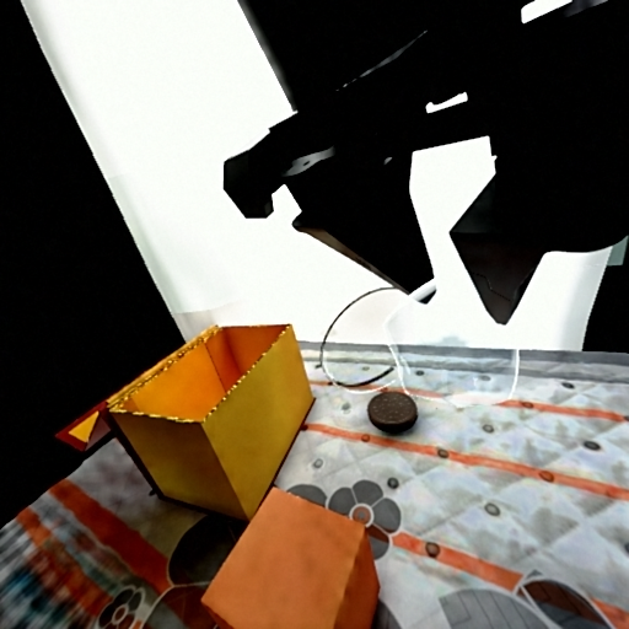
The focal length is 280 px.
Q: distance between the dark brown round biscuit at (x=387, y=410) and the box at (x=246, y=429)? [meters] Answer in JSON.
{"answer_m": 0.13}
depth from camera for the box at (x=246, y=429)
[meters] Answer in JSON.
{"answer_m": 0.21}
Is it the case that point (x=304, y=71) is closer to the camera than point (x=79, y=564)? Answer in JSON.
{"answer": true}
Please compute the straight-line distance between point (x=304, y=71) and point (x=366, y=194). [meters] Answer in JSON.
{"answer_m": 0.05}
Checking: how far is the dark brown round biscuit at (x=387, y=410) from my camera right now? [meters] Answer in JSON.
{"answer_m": 0.27}
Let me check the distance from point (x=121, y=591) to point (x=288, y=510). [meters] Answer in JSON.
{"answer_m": 0.14}
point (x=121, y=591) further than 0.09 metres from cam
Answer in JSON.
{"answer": true}
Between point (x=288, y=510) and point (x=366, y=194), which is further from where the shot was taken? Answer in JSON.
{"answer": "point (x=288, y=510)"}
